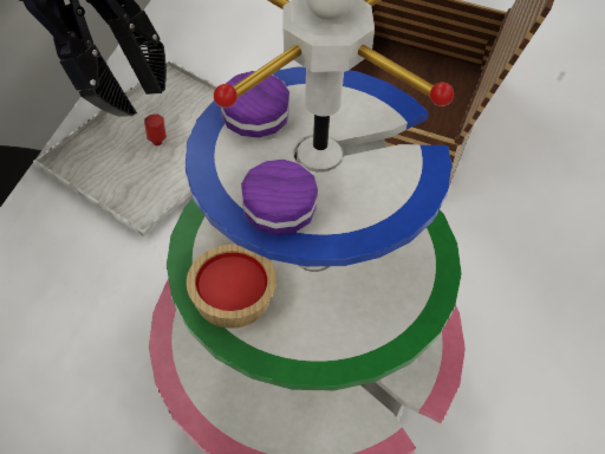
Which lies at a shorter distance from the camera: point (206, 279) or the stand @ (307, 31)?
The stand @ (307, 31)

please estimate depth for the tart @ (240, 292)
46.3 cm

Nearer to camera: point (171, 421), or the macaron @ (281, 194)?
The macaron @ (281, 194)

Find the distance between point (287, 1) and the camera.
37.4 cm

